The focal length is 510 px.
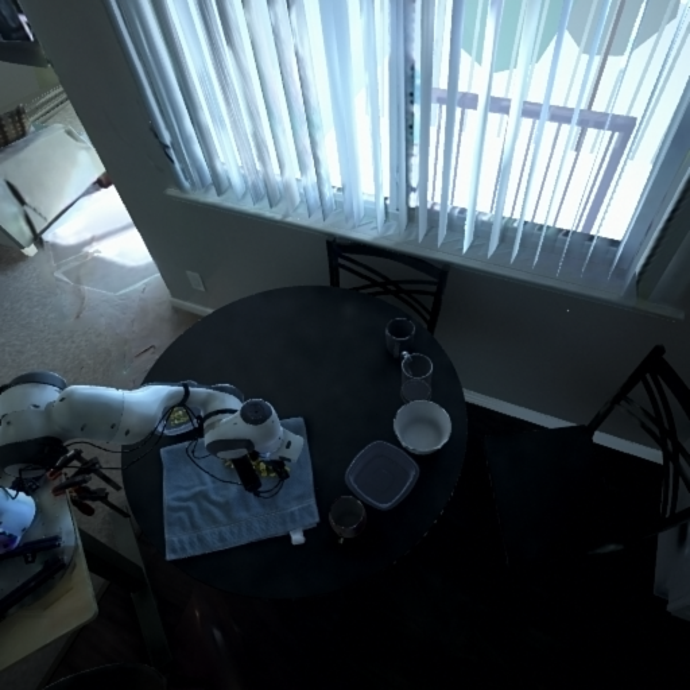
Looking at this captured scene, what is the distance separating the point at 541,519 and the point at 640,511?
0.680 meters

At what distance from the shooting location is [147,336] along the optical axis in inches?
109.48

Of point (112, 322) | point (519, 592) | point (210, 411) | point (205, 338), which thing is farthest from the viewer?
point (112, 322)

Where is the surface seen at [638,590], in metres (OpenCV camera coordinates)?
(1.073, 0.900, 1.884)

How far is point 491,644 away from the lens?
5.982ft

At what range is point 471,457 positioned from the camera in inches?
87.94

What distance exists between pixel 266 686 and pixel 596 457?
4.590 ft

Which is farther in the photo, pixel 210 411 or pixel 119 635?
pixel 119 635

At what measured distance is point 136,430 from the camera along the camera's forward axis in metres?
1.041

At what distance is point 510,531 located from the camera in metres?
1.635

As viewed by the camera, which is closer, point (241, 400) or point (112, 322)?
point (241, 400)

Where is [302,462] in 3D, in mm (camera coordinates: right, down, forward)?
(-122, 338, 1477)

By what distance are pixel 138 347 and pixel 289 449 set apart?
5.852 feet

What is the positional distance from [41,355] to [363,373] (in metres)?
2.027

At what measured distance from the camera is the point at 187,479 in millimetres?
1473

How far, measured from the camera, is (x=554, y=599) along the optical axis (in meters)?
1.891

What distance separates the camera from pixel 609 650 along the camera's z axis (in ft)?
5.858
